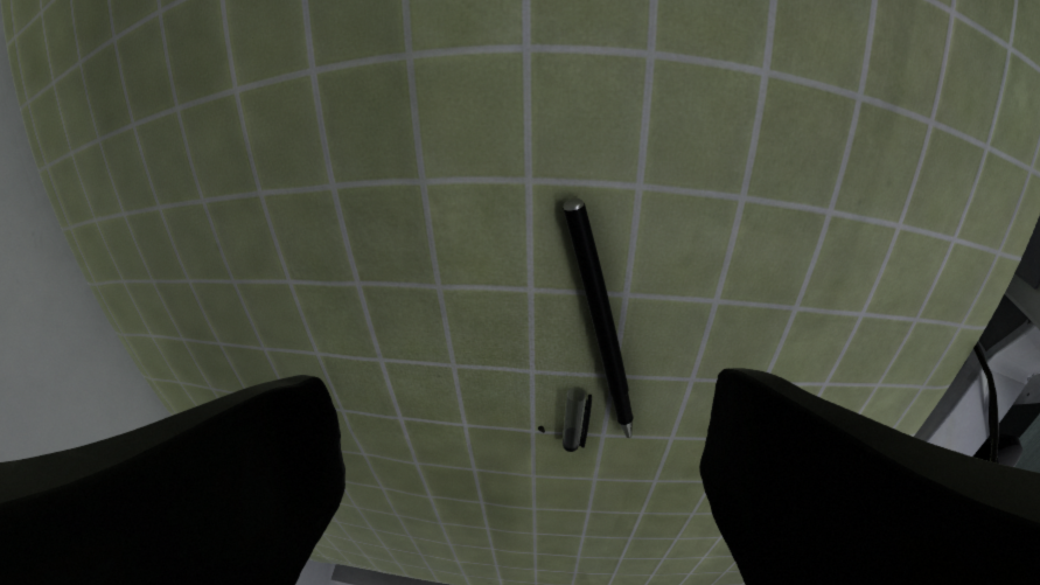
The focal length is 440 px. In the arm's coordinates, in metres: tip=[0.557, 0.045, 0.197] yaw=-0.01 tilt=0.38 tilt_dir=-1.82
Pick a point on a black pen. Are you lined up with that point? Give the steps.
Black pen: at (609, 352)
Where the gripper would land: (555, 190)
Error right in the image ~ 0.025 m
Error up in the image ~ -0.068 m
Image right, in the arm's axes = (cos(yaw), sin(yaw)) = (cos(-0.01), sin(-0.01)) = (1.000, -0.010)
Image up, in the arm's axes = (-sin(yaw), cos(yaw)) = (0.010, 1.000)
Move = error right * image right + error up * image up = 0.025 * (1.000, -0.010) + (-0.068) * (0.010, 1.000) = (0.024, -0.068) m
Target = tip + move = (0.557, 0.045) + (0.024, -0.068) = (0.581, -0.023) m
Distance to move = sqrt(0.024**2 + (-0.068)**2) = 0.072 m
Lined up (within 0.02 m)? 0.072 >= 0.02, so no
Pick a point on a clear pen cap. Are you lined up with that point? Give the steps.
Clear pen cap: at (579, 405)
Where the gripper would land: (555, 190)
Error right in the image ~ 0.014 m
Error up in the image ~ -0.103 m
Image right, in the arm's axes = (cos(yaw), sin(yaw)) = (cos(-0.01), sin(-0.01)) = (1.000, -0.010)
Image up, in the arm's axes = (-sin(yaw), cos(yaw)) = (0.010, 1.000)
Move = error right * image right + error up * image up = 0.014 * (1.000, -0.010) + (-0.103) * (0.010, 1.000) = (0.013, -0.103) m
Target = tip + move = (0.557, 0.045) + (0.013, -0.103) = (0.570, -0.058) m
Distance to move = sqrt(0.013**2 + (-0.103)**2) = 0.104 m
Lined up (within 0.02 m)? 0.104 >= 0.02, so no
